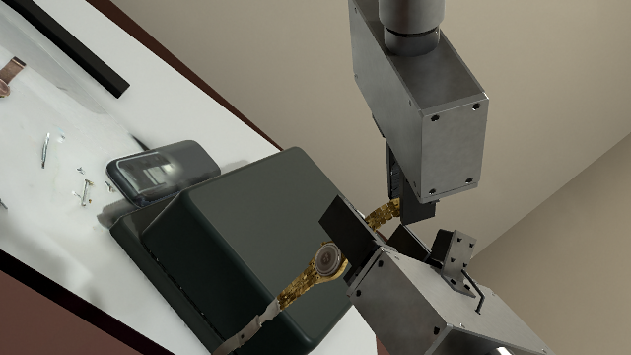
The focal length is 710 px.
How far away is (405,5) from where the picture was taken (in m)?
0.425

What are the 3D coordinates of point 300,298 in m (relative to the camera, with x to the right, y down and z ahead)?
(-0.020, 0.161, 0.940)

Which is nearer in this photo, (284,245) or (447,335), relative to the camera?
(447,335)

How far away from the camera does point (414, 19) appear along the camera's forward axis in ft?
1.416

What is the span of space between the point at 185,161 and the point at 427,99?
82.1 cm

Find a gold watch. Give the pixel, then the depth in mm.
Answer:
[330, 259], 613 mm

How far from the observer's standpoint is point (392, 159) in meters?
0.567

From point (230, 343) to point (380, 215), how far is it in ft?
0.656

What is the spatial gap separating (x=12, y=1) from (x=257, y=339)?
705mm

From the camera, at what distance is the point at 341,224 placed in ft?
1.846

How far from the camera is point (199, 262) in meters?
0.920

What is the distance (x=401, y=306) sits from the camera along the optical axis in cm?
46.1

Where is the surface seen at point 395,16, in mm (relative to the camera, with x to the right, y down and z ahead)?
(49, -99, 434)

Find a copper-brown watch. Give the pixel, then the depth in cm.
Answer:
[5,73], 103.9 cm

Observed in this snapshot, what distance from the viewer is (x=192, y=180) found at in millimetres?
1172

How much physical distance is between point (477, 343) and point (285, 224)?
611 millimetres

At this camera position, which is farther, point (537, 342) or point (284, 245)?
point (284, 245)

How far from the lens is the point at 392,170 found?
0.570 metres

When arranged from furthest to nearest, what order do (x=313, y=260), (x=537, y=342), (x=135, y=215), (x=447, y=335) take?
(x=135, y=215)
(x=313, y=260)
(x=537, y=342)
(x=447, y=335)
